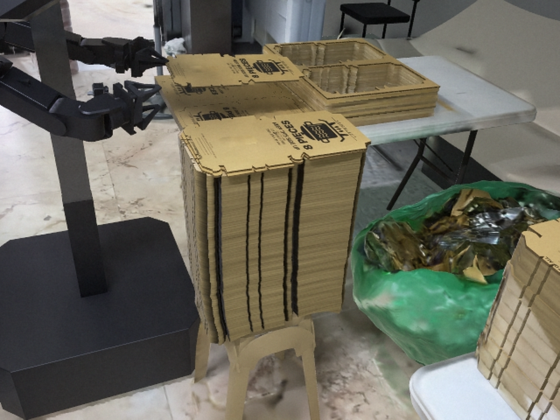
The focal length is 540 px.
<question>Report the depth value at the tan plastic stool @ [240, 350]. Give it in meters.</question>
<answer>1.37</answer>
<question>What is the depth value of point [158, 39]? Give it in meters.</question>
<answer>3.24</answer>
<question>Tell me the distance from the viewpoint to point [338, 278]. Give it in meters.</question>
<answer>1.37</answer>
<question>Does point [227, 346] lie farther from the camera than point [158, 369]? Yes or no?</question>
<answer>no</answer>
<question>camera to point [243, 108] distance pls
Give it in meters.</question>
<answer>1.68</answer>
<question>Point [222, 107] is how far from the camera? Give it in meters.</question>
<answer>1.67</answer>
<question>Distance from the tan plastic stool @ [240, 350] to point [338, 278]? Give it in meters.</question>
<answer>0.31</answer>
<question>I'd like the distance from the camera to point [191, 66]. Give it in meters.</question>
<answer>1.52</answer>
